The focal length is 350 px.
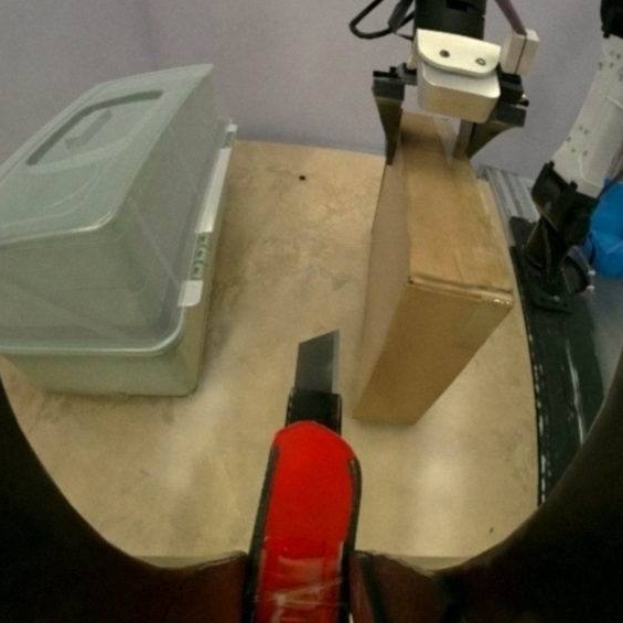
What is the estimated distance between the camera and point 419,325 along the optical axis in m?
0.190

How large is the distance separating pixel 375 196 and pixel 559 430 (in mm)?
430

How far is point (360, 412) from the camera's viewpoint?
0.297m

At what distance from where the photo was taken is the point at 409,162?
0.247m

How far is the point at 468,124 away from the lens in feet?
0.838

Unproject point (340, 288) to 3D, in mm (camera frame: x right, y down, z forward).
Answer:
(34, -27, 415)

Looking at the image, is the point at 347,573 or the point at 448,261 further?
the point at 448,261

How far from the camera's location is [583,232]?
0.341 m

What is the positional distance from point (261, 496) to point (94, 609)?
8.3 centimetres

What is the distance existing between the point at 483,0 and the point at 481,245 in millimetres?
190

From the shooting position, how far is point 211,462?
0.930ft

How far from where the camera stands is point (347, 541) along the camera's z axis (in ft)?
0.292

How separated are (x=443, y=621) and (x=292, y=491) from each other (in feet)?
0.241

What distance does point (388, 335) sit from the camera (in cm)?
20.2

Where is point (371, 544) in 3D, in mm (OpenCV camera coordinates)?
(50, 193, 244)

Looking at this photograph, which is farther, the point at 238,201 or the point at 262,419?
the point at 238,201

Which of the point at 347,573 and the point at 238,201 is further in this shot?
the point at 238,201
